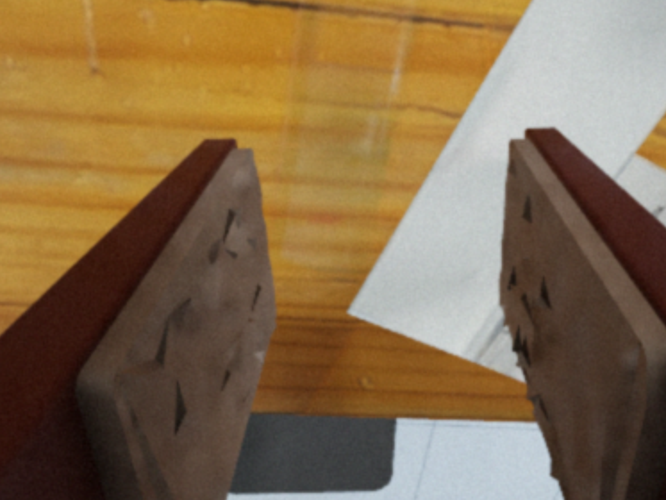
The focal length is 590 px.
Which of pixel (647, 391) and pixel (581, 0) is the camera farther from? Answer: pixel (581, 0)
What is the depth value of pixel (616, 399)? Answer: 3.4 centimeters
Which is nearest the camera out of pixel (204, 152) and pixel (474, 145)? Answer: pixel (204, 152)
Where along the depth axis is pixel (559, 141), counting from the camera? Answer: 5.9 centimeters
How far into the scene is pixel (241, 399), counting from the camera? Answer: 5.8 centimeters
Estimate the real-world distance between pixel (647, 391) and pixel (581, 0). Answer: 13.9 centimeters
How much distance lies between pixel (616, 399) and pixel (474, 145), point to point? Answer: 13.6 centimeters
